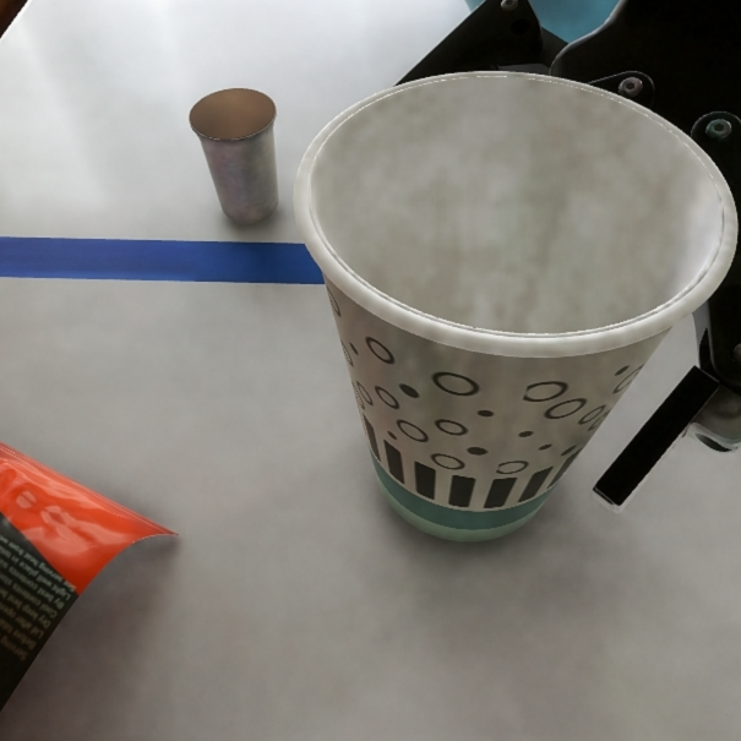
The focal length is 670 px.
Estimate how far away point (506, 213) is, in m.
0.182
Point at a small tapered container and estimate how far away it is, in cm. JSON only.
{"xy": [236, 126], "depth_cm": 25.9}
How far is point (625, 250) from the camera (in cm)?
16.4
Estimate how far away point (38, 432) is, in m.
0.230
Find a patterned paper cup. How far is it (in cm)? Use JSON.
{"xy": [504, 241], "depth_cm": 18.9}
